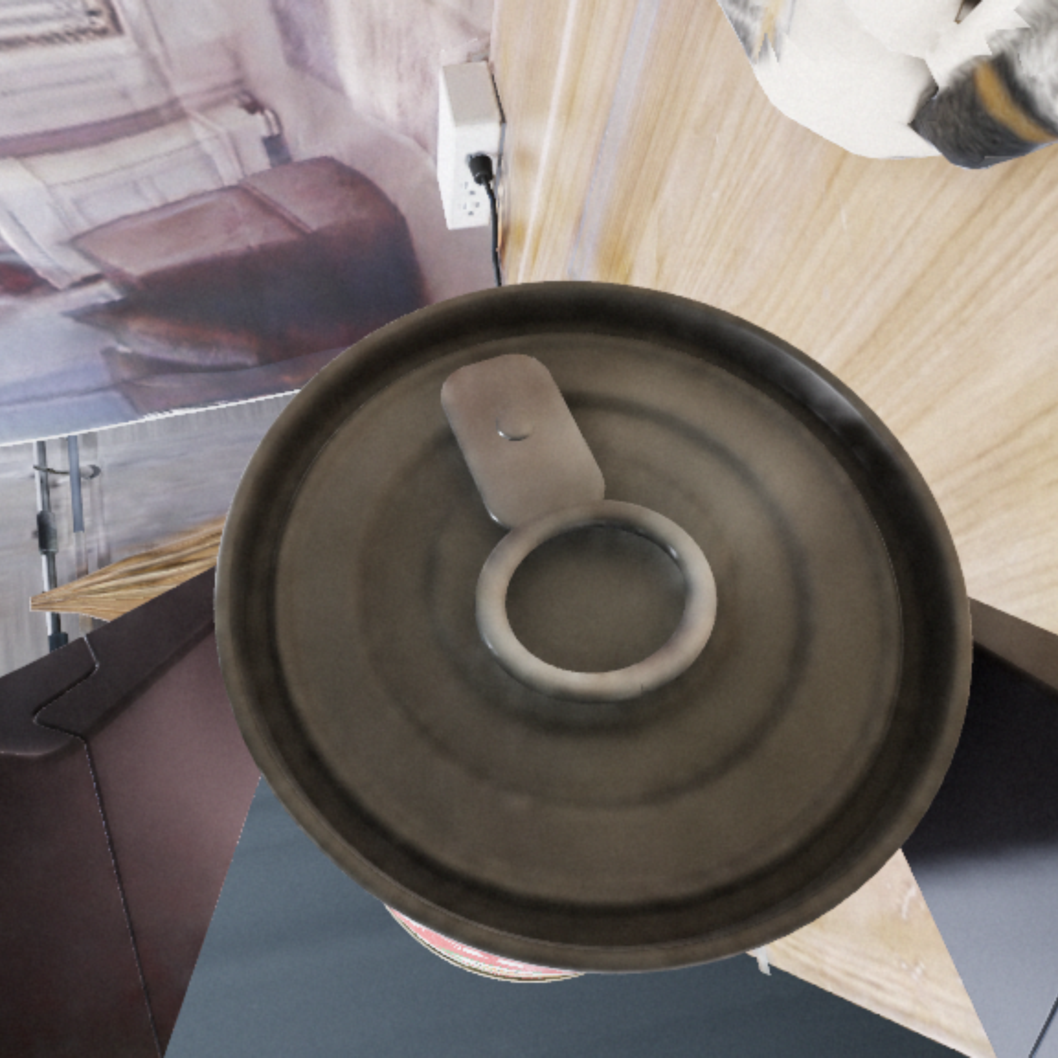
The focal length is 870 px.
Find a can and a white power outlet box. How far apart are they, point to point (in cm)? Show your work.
Can: pixel (706, 664), depth ≈ 7.8 cm
White power outlet box: pixel (471, 190), depth ≈ 82.2 cm
Offset in the image plane ≈ 33.4 cm
Depth offset = 82.2 - 7.8 = 74.4 cm
Distance = √(offset in the image plane² + depth offset²) = √(33.4² + 74.4²) = 81.6 cm
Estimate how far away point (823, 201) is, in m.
0.306
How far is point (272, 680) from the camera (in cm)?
7.8
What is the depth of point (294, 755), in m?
0.074
